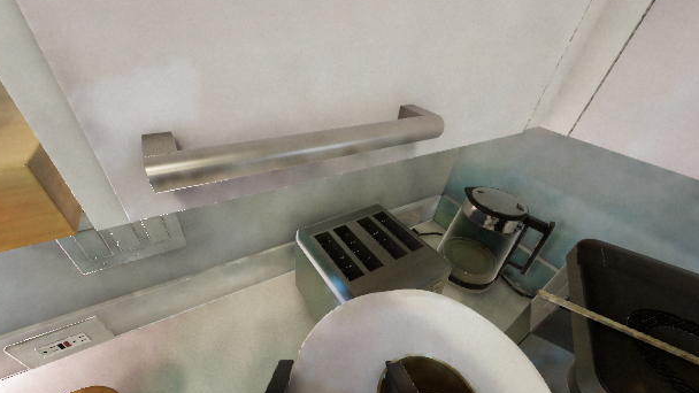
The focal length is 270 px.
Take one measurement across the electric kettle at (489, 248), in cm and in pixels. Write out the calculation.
Physical size ~ 26.4 cm
Edges: (469, 289), (515, 196)
Size in the image = sqrt((515 - 469)**2 + (289 - 196)**2) = 104 px
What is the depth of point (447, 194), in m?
0.912
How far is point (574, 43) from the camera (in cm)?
25.6
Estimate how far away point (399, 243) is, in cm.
57.2
